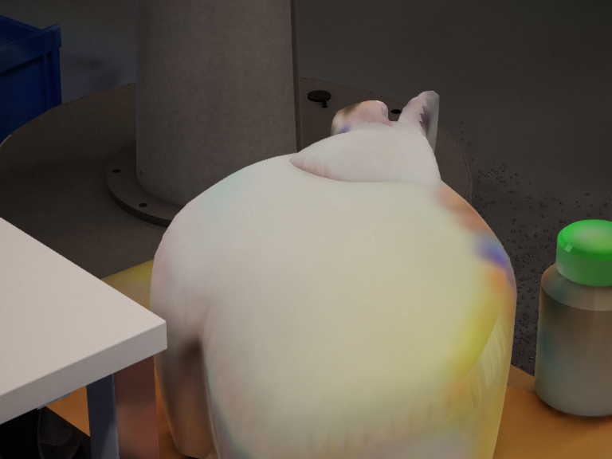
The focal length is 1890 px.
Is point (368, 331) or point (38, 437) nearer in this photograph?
point (368, 331)

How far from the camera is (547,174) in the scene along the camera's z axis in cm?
281.4

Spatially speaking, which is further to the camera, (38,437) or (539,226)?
(539,226)

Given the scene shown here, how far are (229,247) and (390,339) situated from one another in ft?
0.40

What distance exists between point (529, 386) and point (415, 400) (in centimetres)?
25.8

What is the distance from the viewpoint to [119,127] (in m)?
2.18

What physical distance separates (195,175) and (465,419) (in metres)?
0.94

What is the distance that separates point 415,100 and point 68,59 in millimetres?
2028

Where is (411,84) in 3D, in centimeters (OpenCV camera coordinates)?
(17.3, -23.7, 309.8)

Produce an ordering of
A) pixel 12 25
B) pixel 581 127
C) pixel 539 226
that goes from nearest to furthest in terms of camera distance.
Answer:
pixel 12 25 → pixel 539 226 → pixel 581 127

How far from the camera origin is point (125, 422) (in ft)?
3.71

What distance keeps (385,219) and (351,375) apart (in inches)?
5.02

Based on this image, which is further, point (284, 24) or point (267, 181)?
point (284, 24)

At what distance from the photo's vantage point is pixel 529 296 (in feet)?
8.20

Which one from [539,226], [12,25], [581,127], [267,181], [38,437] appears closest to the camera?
[267,181]

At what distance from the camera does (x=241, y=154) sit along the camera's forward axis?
1.96 metres

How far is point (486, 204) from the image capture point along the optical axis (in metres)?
2.73

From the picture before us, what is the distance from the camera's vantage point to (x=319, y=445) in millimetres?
1051

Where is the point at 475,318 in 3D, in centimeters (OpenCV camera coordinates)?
(9.8, 5.1, 108.7)

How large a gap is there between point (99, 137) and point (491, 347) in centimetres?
113.8

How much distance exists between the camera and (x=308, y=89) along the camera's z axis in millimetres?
2271

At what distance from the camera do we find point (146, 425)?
3.755 ft

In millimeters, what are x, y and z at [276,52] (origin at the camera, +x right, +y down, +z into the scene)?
(-31, -181, 1933)
